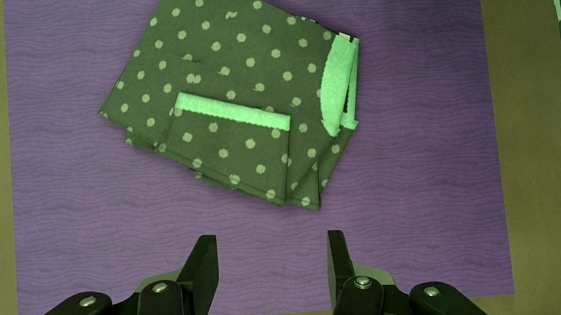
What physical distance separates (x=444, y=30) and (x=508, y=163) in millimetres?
201

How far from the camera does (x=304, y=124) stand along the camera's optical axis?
1.266 feet

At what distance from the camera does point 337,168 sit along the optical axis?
0.406m

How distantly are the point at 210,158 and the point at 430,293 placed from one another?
289 mm

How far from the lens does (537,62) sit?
1.635ft

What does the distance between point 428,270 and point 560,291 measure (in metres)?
0.221

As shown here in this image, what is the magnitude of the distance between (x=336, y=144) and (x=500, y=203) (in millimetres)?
174

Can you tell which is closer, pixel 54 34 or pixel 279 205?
pixel 279 205

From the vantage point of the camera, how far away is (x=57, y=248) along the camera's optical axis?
1.374ft

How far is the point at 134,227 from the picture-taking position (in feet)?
1.362

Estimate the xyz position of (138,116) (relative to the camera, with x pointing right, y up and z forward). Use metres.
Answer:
(-0.137, 0.040, 0.398)

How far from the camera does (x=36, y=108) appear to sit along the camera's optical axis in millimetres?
427

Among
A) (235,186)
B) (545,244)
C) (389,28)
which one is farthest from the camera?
(545,244)

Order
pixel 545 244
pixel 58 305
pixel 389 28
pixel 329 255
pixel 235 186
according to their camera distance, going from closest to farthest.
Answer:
pixel 58 305
pixel 329 255
pixel 235 186
pixel 389 28
pixel 545 244

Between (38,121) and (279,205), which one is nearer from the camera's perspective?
(279,205)

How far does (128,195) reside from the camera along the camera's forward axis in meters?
0.417

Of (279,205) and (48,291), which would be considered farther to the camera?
(48,291)

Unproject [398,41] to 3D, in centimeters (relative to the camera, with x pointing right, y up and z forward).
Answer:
(12.1, 11.8, 40.8)

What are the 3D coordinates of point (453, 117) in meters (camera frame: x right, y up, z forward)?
(0.174, 0.041, 0.402)

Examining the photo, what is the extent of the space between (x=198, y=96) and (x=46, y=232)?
211mm

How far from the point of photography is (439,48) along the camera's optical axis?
15.96 inches

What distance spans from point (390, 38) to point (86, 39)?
31.2 centimetres

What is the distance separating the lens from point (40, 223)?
1.381 ft
